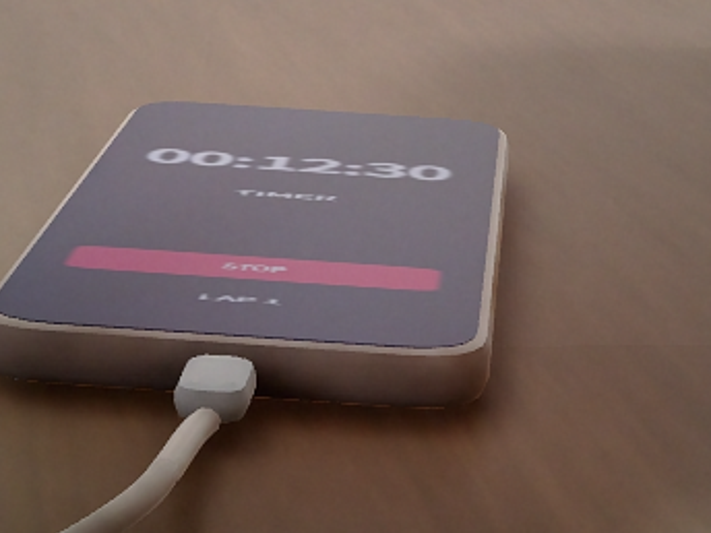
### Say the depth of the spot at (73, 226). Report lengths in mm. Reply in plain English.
Its depth is about 430 mm.

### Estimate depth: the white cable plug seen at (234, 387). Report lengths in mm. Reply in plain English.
Roughly 360 mm from the viewpoint.

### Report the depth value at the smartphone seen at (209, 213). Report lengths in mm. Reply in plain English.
I'd say 442 mm.

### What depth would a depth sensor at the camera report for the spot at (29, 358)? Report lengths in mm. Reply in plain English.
The camera is 378 mm from the spot at (29, 358).

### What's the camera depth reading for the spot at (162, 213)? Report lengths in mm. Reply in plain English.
Depth: 441 mm.

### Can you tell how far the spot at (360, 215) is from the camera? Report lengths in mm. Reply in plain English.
I'd say 446 mm.

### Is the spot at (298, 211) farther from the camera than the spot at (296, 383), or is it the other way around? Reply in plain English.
The spot at (298, 211).

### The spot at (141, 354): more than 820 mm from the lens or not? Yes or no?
no

